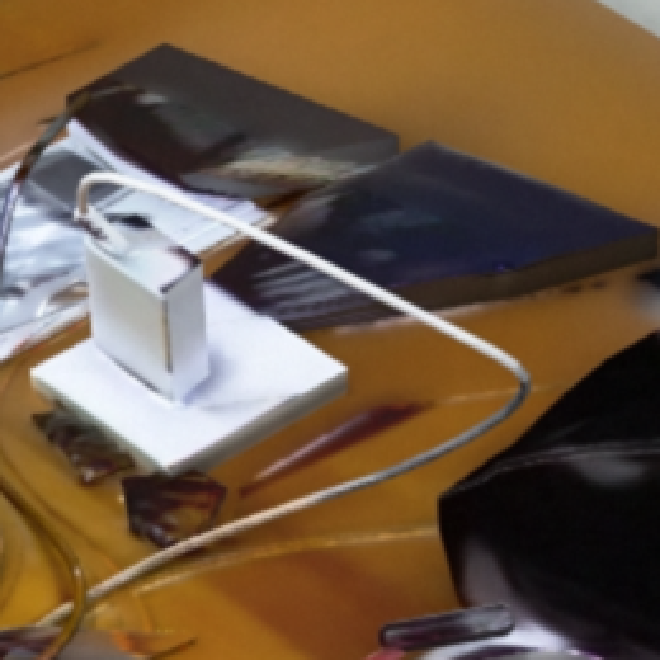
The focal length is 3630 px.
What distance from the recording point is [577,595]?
1.52 metres

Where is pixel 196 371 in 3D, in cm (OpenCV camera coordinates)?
(-6.0, 1.9, 162.5)

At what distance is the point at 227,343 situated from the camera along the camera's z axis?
5.433 ft

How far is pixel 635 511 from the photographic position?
153.7cm

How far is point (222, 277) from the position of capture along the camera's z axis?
1.68m

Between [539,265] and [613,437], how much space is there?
15.3 centimetres

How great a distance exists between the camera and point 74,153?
69.80 inches

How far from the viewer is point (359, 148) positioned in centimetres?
175.5

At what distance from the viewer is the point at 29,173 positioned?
1761 mm

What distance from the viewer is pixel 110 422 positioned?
5.305ft

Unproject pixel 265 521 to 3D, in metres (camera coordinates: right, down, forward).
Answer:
(-0.028, 0.083, 1.571)

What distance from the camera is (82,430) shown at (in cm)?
162.7

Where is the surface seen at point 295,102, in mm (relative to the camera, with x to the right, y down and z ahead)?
(-17, -111, 1778)

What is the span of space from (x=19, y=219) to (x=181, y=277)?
0.572 ft
